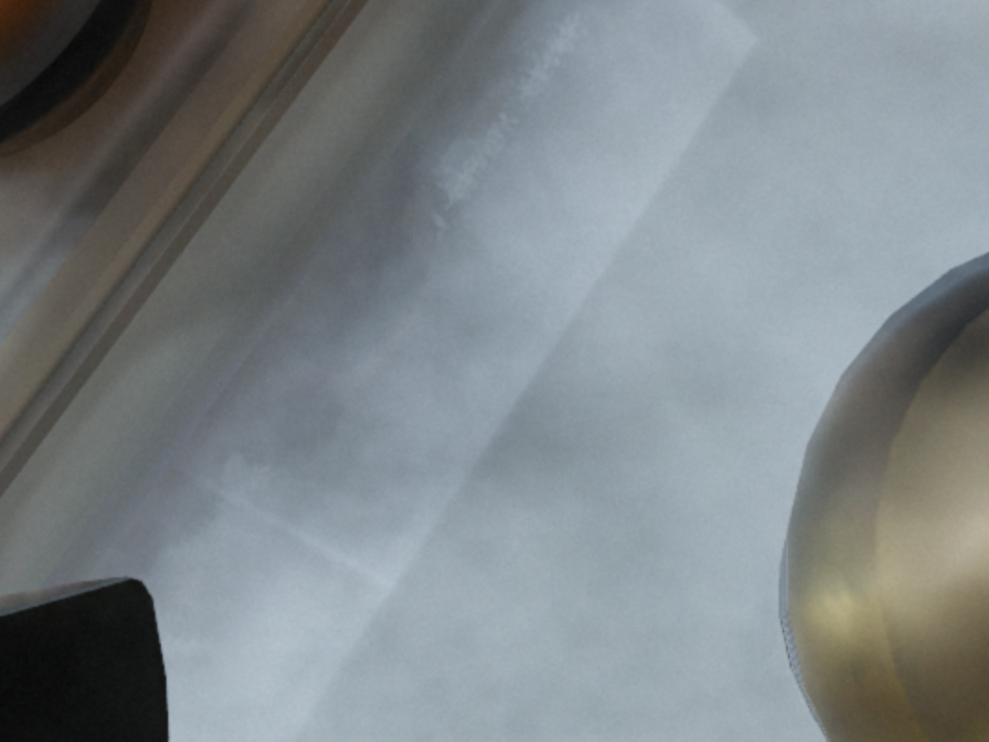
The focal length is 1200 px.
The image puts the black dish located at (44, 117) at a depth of 12 inches.
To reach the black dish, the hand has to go left.
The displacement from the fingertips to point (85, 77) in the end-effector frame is 6 inches to the left, 1 inch up and 9 inches forward.
